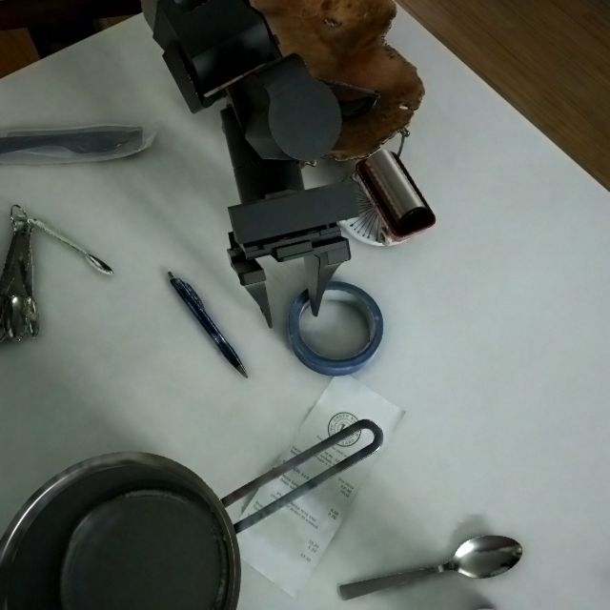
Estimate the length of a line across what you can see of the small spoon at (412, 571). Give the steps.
True size ≈ 16.4 cm
Edges: (339, 586), (522, 549)
Apparent size = sqrt((522 - 339)^2 + (586 - 549)^2) = 187 px
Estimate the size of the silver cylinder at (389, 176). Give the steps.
True size ≈ 8.7 cm
Edges: (375, 152), (416, 223)
Apparent size = sqrt((416 - 375)^2 + (223 - 152)^2) = 82 px
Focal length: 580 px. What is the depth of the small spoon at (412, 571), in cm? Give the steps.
Distance from the camera = focal length * true size / apparent size = 580 * 16.4 / 187 = 50.9 cm
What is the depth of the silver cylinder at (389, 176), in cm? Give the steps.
Distance from the camera = focal length * true size / apparent size = 580 * 8.7 / 82 = 61.5 cm
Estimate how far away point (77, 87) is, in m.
0.707
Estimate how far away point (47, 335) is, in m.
0.579
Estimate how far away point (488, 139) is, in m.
0.708
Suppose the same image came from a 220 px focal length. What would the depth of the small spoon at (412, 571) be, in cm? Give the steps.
Distance from the camera = focal length * true size / apparent size = 220 * 16.4 / 187 = 19.3 cm
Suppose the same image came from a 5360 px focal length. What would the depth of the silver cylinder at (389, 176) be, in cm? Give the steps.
Distance from the camera = focal length * true size / apparent size = 5360 * 8.7 / 82 = 568.7 cm
